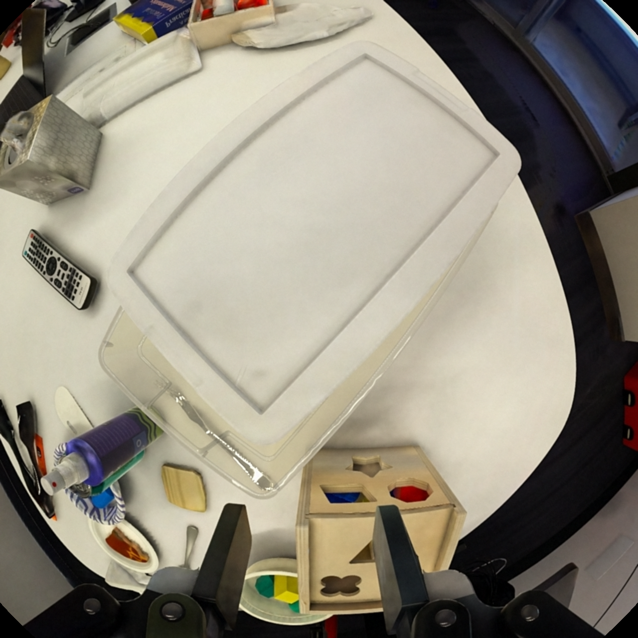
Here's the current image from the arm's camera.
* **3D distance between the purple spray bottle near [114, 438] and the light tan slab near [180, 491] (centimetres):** 15.0
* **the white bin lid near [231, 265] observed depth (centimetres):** 19.9
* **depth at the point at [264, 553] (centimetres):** 33.2
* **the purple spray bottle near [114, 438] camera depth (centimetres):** 22.8
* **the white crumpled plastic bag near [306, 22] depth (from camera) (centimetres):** 28.7
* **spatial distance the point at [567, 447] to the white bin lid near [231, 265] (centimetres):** 180.3
